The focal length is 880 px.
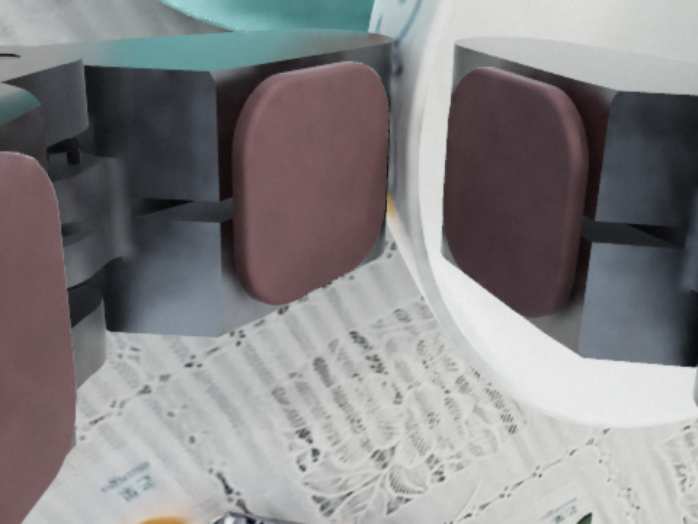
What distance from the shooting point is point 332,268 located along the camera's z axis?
12.2 centimetres

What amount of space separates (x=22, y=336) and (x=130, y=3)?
0.17m

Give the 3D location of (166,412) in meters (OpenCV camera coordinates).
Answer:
(-0.059, 0.048, 0.284)

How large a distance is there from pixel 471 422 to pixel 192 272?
23.4cm

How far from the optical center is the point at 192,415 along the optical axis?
11.31 inches

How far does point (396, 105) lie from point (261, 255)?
1.40 inches

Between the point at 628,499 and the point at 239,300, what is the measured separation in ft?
1.01

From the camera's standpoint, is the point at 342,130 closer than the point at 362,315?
Yes

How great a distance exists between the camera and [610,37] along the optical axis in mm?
191

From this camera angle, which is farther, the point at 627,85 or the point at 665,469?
the point at 665,469

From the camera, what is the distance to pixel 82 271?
99 mm

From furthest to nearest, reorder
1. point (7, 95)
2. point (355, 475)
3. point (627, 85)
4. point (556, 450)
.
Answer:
point (556, 450) → point (355, 475) → point (627, 85) → point (7, 95)

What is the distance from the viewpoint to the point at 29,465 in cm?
7.4

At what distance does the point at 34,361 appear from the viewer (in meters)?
0.07

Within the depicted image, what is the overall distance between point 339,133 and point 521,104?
0.02 metres

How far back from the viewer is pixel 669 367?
0.600 ft

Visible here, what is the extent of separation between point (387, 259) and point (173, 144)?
18.5 cm

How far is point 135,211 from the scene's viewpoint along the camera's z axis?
0.10 meters

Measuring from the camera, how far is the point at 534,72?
109 mm

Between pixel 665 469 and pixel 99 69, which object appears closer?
pixel 99 69

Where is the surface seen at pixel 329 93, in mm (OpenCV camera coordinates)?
(-3, -22, 112)

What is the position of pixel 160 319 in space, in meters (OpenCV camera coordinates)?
(-0.023, 0.007, 0.110)

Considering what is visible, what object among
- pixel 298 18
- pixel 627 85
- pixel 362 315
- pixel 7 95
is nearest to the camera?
pixel 7 95
